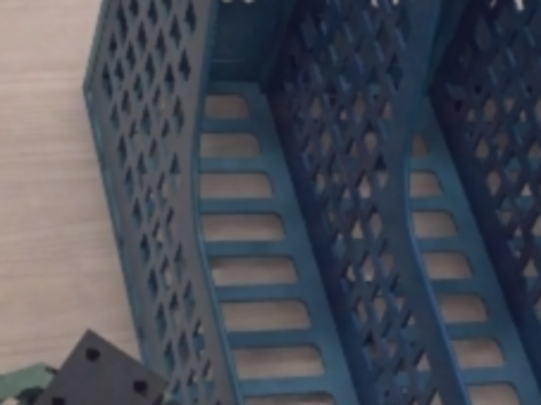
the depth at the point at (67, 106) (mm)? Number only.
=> 764
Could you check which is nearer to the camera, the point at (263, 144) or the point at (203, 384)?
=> point at (203, 384)
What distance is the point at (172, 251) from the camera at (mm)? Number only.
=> 641
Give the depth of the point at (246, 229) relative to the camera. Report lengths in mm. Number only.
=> 741
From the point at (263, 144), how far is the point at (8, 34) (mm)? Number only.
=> 127
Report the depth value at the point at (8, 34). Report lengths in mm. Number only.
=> 785
